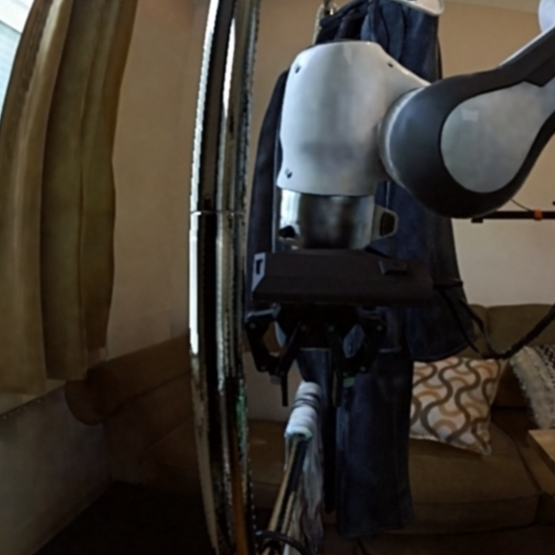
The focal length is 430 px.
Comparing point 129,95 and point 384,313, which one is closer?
point 384,313

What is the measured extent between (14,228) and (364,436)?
919 millimetres

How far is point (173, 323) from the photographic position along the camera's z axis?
7.696ft

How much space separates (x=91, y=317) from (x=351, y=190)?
3.788ft

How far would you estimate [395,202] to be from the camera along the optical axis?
1.649 feet

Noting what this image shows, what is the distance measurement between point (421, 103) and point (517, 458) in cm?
129.5

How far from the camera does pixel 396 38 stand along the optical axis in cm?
55.2

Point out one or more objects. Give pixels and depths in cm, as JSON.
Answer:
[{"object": "clothes rack", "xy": [216, 435], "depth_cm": 17.1}, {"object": "curtain", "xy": [42, 188], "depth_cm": 109.6}]

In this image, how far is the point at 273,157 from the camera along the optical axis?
885 mm

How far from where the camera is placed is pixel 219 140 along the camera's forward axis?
0.164 meters

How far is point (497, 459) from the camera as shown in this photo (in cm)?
113.7

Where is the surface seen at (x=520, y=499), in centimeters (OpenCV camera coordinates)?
(62.5, 61.0, 91.7)

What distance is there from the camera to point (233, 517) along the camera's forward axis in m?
0.174

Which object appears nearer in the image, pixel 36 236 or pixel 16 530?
pixel 36 236

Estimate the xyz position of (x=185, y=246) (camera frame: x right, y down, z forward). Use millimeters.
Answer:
(-504, -166, 2306)

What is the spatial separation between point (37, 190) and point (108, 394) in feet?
2.228

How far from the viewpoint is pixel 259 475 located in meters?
1.146

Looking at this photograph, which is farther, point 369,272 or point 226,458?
point 369,272
